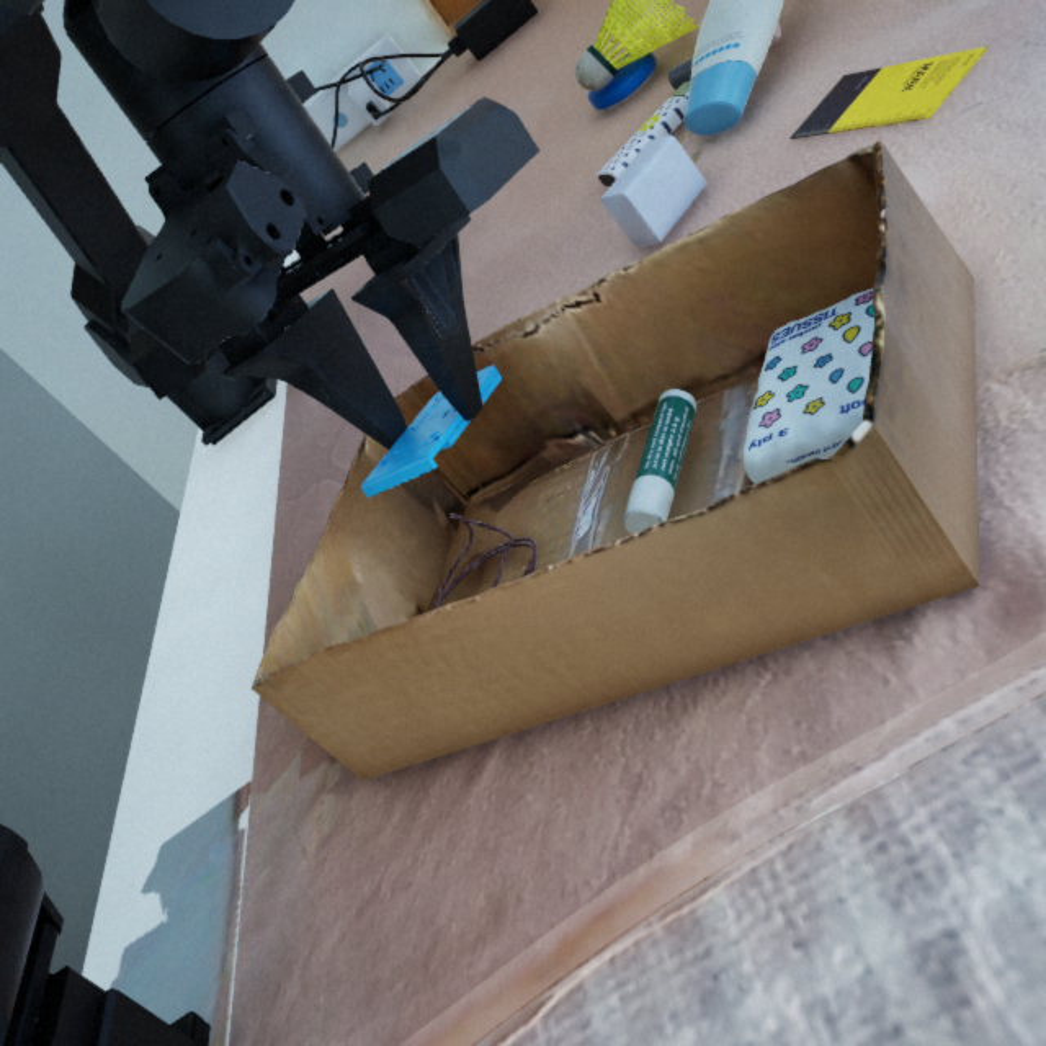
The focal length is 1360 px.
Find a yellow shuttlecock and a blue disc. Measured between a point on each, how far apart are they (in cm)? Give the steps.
Yellow shuttlecock: at (587, 66), depth: about 93.0 cm
Blue disc: at (603, 100), depth: about 94.3 cm
Offset in the image plane: about 2.3 cm
Depth offset = 94.3 - 93.0 = 1.3 cm
Total distance = sqrt(offset in the image plane^2 + depth offset^2) = sqrt(2.3^2 + 1.3^2) = 2.6 cm
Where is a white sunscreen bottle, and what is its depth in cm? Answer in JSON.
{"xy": [739, 36], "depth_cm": 78.1}
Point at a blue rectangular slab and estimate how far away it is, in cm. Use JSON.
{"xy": [393, 469], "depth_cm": 53.1}
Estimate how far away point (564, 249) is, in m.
0.821
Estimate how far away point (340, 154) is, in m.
1.438
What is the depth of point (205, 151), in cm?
49.2
